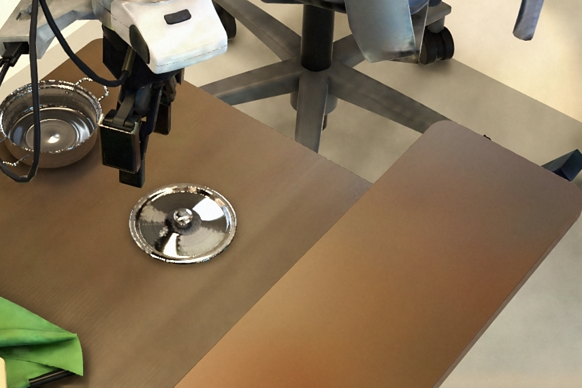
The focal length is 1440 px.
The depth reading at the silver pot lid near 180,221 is 1.31 metres.
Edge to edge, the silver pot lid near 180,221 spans 0.10 metres.
